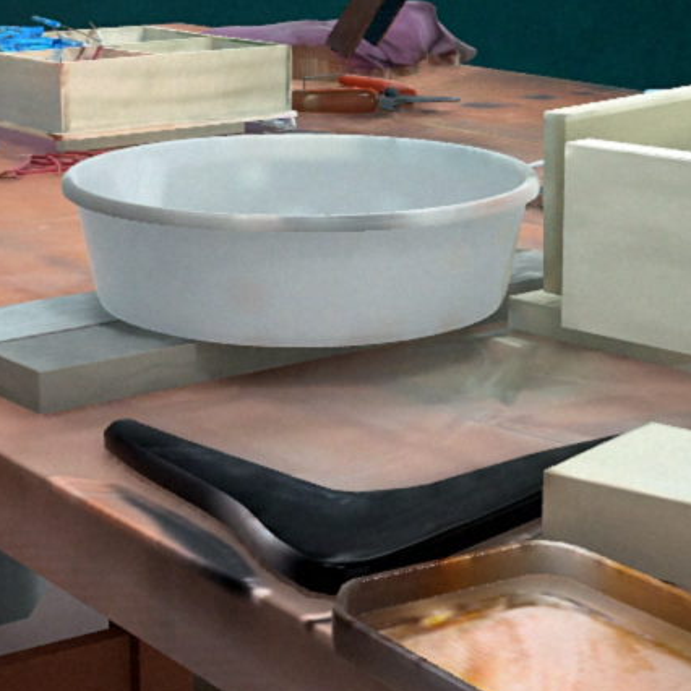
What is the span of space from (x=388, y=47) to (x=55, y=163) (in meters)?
0.52

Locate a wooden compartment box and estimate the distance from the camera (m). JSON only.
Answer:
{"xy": [159, 72], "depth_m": 1.318}

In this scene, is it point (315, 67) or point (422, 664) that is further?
point (315, 67)

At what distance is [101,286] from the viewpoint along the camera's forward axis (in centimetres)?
78.8

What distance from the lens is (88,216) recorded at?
77.6cm

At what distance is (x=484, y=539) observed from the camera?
0.59 metres

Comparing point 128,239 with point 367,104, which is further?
point 367,104

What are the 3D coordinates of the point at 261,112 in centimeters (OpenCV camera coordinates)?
(-5.6, -15.8, 137.4)

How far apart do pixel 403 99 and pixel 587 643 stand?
3.249 ft

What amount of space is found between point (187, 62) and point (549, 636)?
861mm

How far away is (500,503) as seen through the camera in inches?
23.70

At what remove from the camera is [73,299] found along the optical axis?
0.83 m

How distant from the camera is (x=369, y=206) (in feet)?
2.94

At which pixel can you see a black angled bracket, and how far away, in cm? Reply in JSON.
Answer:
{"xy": [244, 500], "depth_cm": 60.5}

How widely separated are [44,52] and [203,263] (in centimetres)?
66.5

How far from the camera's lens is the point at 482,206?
748mm

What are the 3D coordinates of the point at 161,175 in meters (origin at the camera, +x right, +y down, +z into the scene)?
(-0.079, -0.073, 0.875)

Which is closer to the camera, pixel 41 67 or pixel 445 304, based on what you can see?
pixel 445 304

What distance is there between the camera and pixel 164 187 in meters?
0.88
